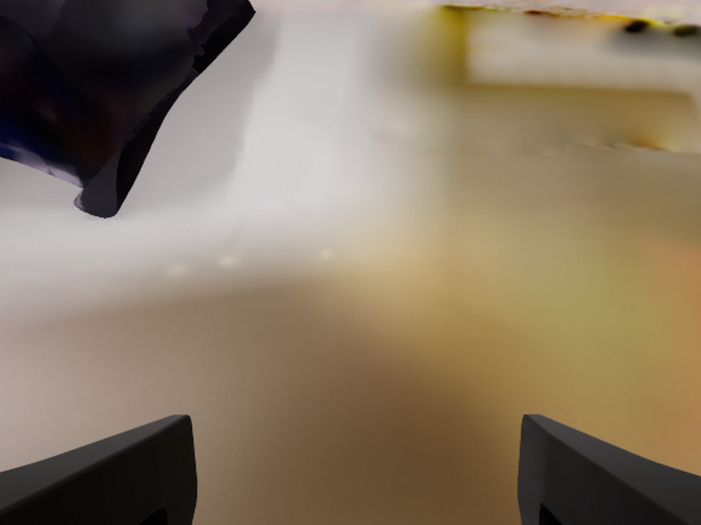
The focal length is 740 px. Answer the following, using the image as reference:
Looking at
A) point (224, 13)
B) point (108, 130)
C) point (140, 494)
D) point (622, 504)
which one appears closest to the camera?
point (622, 504)

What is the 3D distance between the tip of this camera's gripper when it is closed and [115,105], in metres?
0.21

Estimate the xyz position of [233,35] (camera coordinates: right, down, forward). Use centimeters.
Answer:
(-5.8, -11.2, 36.9)

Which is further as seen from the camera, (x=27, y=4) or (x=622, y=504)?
(x=27, y=4)

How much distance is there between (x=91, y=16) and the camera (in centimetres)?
27.6

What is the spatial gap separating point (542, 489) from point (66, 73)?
23.7 cm

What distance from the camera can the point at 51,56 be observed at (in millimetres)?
267

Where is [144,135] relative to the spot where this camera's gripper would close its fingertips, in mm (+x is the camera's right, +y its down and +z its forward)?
(-87, -82, 203)

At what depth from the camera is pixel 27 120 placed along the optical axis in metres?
0.28

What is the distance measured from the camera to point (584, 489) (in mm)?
77

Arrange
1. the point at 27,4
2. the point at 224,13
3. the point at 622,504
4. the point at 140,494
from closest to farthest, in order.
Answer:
the point at 622,504
the point at 140,494
the point at 27,4
the point at 224,13

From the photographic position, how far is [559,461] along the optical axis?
86mm

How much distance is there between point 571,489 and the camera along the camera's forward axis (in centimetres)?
8.1

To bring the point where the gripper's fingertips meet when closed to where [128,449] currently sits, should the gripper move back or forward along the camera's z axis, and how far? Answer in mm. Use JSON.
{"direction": "back", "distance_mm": 27}

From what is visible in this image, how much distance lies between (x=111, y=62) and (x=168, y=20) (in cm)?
3.1

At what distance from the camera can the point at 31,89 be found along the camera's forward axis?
27.5 cm

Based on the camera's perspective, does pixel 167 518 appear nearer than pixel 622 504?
No

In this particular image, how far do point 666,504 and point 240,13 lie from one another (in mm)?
358

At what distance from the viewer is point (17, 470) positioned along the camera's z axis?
74mm

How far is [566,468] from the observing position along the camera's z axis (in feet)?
0.27

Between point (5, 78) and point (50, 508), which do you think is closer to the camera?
point (50, 508)

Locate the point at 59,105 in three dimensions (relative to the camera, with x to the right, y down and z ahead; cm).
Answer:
(-10.7, -5.8, 27.9)

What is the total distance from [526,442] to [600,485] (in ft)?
0.11

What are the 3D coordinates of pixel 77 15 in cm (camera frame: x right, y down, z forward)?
(-9.8, -8.9, 27.3)

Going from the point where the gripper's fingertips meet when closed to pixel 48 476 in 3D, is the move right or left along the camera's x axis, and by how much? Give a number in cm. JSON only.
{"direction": "left", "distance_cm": 2.9}
